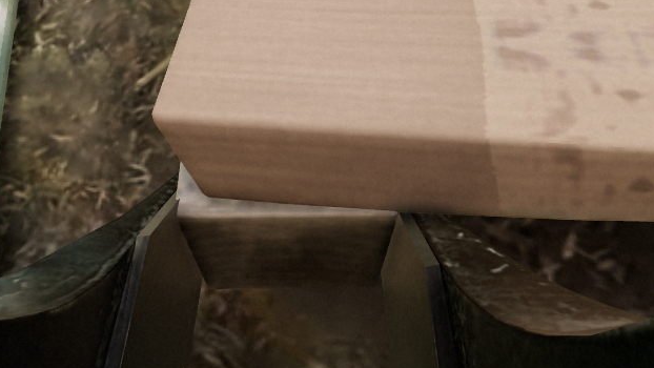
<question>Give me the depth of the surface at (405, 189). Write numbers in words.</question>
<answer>Eleven centimetres.</answer>
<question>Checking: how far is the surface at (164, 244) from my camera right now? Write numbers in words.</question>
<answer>Ten centimetres.</answer>
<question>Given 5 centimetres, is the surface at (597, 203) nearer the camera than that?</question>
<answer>No.</answer>
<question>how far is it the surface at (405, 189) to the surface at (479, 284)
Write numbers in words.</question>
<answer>Three centimetres.</answer>
